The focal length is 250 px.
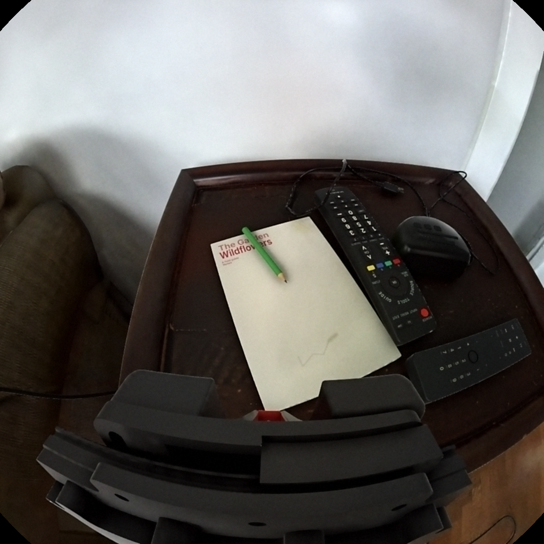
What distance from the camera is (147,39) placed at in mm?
210

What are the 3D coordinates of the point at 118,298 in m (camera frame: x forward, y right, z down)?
(0.593, -0.420, 0.072)

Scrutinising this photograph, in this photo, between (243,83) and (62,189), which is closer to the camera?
(243,83)

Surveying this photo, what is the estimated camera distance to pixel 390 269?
0.226 m

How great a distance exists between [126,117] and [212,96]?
14.7 cm

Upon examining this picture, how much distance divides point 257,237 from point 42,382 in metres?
0.365

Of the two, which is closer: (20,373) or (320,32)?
(20,373)

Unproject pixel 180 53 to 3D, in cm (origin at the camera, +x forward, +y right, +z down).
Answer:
(24.0, -12.8, -30.7)

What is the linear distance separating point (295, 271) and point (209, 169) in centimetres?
22.2

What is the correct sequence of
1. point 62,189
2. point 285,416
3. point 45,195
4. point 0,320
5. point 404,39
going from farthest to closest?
point 62,189 → point 45,195 → point 404,39 → point 0,320 → point 285,416

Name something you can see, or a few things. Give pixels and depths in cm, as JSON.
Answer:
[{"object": "white notepad", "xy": [314, 329], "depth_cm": 20.9}, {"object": "green writing utensil", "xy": [267, 258], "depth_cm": 25.1}, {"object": "black remote", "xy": [366, 249], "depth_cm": 24.1}, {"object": "black cord", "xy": [417, 194], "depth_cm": 33.0}]

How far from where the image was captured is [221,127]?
0.346m

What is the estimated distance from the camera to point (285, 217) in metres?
0.312

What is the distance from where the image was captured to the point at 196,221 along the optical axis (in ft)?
1.027

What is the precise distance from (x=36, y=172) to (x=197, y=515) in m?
0.570

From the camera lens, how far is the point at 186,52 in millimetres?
240

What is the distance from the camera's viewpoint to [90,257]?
398 millimetres

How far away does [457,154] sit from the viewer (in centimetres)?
37.6
